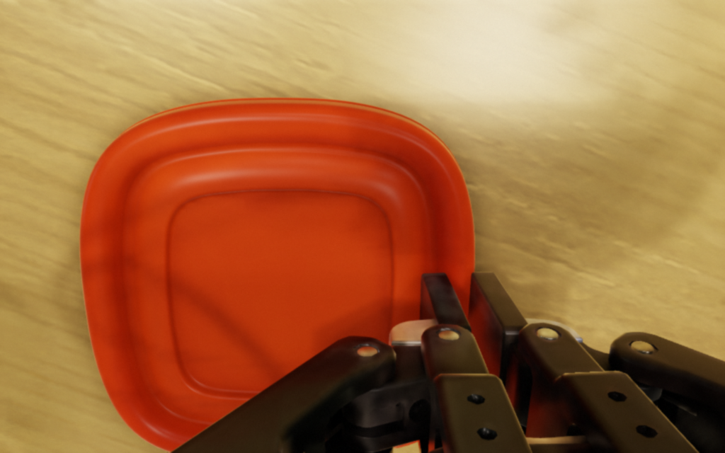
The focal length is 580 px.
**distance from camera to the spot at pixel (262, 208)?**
163 mm.

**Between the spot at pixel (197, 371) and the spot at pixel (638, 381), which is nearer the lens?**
The spot at pixel (638, 381).

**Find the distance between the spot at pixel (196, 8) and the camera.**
159 mm.

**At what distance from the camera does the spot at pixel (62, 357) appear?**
190 mm.

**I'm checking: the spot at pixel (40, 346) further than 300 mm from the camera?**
No.

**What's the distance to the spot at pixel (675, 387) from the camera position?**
113 mm.

